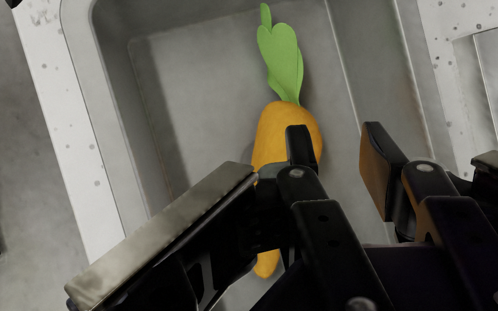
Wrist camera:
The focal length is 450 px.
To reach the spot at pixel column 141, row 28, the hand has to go left.
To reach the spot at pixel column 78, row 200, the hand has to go left.
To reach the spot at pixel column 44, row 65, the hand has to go left.
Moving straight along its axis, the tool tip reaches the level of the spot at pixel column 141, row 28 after 13.0 cm.
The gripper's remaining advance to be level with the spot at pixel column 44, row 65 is 6.1 cm.
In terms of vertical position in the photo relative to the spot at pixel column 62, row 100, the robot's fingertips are further down.
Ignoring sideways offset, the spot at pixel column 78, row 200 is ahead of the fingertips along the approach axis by 3.5 cm.
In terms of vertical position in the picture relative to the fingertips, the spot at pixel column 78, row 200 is further down.
